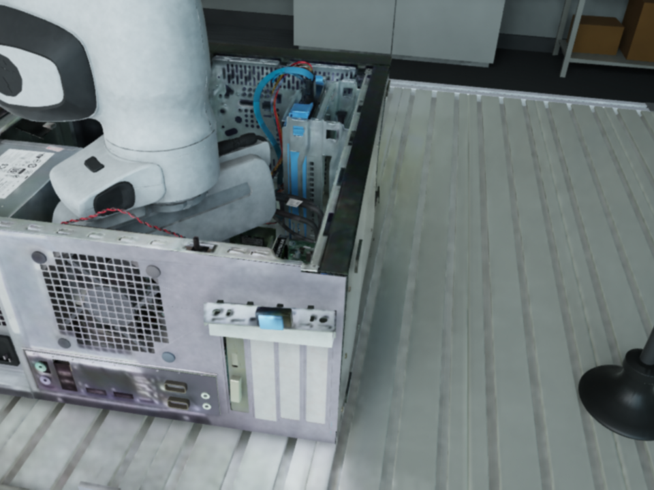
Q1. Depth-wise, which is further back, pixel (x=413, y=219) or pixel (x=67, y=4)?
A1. Pixel (x=413, y=219).

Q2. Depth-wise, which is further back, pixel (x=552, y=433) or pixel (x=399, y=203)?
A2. Pixel (x=399, y=203).

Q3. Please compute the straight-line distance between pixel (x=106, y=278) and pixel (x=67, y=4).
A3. 188 mm.

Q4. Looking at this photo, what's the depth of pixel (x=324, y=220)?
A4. 441 mm.

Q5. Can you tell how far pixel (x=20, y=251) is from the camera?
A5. 419 mm.

